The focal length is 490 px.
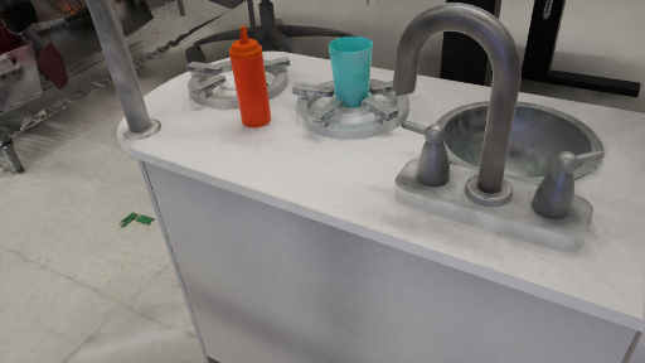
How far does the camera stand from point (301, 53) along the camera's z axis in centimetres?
159.1

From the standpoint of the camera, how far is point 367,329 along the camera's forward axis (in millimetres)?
502

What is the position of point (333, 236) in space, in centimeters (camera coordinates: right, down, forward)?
(1.0, 5.0, 45.0)

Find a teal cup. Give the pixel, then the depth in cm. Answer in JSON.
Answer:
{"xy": [345, 72], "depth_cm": 52.7}

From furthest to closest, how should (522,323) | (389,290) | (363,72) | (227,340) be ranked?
(227,340)
(363,72)
(389,290)
(522,323)

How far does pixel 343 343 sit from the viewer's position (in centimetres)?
54.0

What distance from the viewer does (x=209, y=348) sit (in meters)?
0.744

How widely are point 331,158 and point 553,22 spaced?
128.5 cm

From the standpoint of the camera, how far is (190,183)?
1.724 feet

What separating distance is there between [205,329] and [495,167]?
1.651ft

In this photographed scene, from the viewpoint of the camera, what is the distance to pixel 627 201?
16.36 inches

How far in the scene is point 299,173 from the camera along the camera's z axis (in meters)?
0.478

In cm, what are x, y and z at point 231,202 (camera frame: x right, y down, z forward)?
(-9.4, 2.1, 50.5)

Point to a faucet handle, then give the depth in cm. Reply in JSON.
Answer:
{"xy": [562, 183], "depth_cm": 36.5}

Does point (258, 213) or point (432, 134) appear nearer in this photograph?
point (432, 134)

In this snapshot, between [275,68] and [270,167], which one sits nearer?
[270,167]

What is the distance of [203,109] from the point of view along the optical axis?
603mm

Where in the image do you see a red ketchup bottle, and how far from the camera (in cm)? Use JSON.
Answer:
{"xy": [256, 83], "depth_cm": 52.5}

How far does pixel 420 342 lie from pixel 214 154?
280 millimetres

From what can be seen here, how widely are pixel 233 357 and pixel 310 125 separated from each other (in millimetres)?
383
